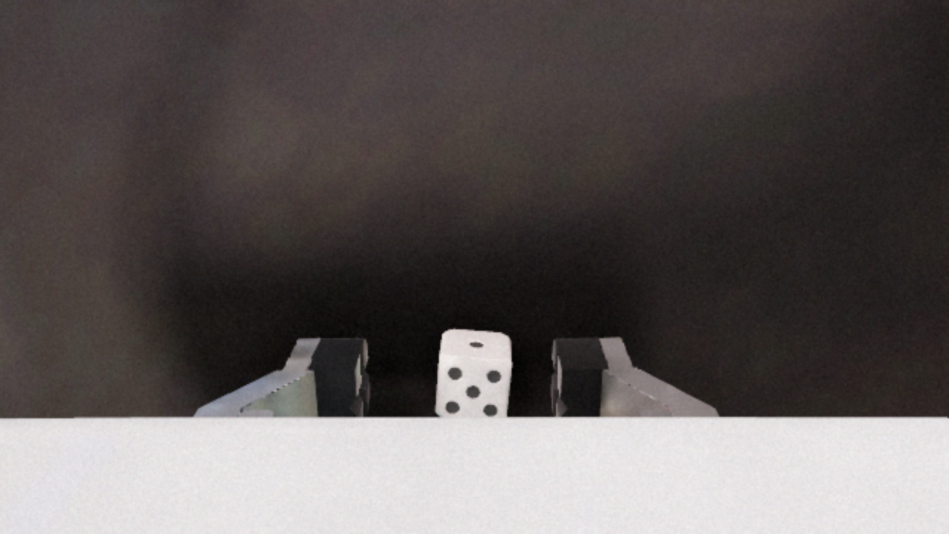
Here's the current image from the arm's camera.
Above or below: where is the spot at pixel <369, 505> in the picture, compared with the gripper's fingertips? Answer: Below.
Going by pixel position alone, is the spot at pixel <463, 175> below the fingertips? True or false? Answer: False.
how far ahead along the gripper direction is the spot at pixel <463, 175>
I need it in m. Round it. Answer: 0.01 metres.
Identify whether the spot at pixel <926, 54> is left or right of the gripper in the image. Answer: Right.
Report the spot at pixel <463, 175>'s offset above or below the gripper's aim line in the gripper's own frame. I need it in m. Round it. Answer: Up: 0.04 metres.
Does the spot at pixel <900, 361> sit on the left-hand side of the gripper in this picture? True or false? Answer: False.
